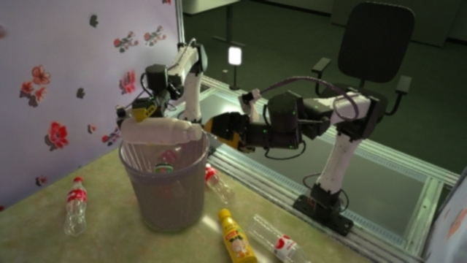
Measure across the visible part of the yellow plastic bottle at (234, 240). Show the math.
Real size: about 6.5 cm
Opposite edges: (225, 245), (245, 235)
Size in pixels = sqrt((245 - 225)^2 + (245 - 235)^2) = 22 px
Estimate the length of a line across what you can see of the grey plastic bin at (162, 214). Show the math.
Real size: about 20.6 cm
Opposite edges: (140, 209), (204, 192)
Size in pixels = sqrt((204 - 140)^2 + (209 - 192)^2) = 66 px
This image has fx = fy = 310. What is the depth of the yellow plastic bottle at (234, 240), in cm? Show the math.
Distance from the camera = focal length * real size / size in pixels = 310 * 6.5 / 22 = 91.6 cm
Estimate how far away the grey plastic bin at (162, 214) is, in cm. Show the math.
Distance from the camera = focal length * real size / size in pixels = 310 * 20.6 / 66 = 96.8 cm
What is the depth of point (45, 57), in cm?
104.5
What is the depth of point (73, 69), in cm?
113.6
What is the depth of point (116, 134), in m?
1.403
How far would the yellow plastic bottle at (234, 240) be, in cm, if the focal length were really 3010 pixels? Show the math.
Distance from the camera = focal length * real size / size in pixels = 3010 * 6.5 / 22 = 889.3 cm
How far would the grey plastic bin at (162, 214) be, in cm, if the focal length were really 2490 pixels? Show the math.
Distance from the camera = focal length * real size / size in pixels = 2490 * 20.6 / 66 = 777.2 cm
